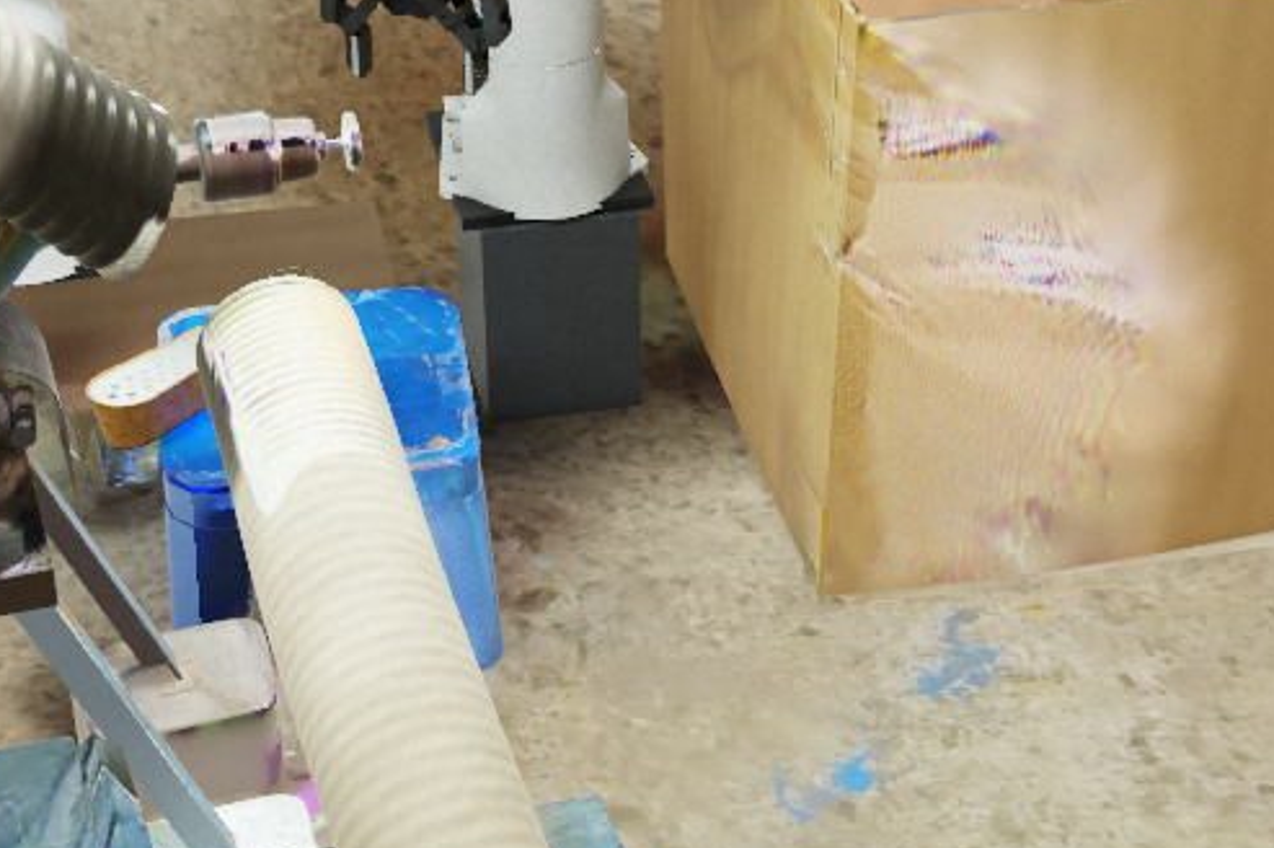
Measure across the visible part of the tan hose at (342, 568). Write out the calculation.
Physical size ~ 10.5 cm
Edges: (258, 599), (431, 537)
Apparent size = sqrt((431 - 258)**2 + (599 - 537)**2) = 184 px
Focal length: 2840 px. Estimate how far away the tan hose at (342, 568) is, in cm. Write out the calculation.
Depth = focal length * physical size / apparent size = 2840 * 10.5 / 184 = 162.1 cm
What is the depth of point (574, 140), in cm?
244.1
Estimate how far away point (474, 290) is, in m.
2.550
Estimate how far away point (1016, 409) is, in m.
2.235
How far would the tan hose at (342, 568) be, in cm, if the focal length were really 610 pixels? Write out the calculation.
Depth = focal length * physical size / apparent size = 610 * 10.5 / 184 = 34.8 cm
